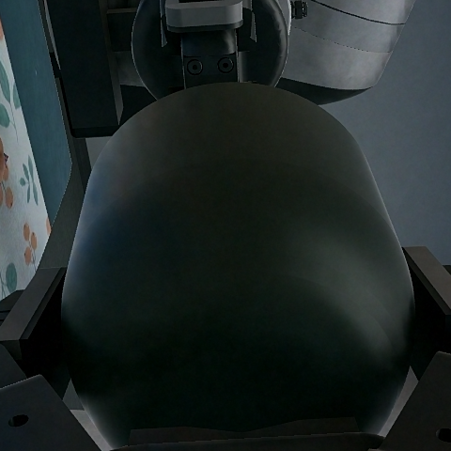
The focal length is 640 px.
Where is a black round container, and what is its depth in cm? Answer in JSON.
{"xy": [175, 298], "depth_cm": 10.2}
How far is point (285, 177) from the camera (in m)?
0.114
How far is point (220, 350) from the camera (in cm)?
10.2
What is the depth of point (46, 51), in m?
0.833
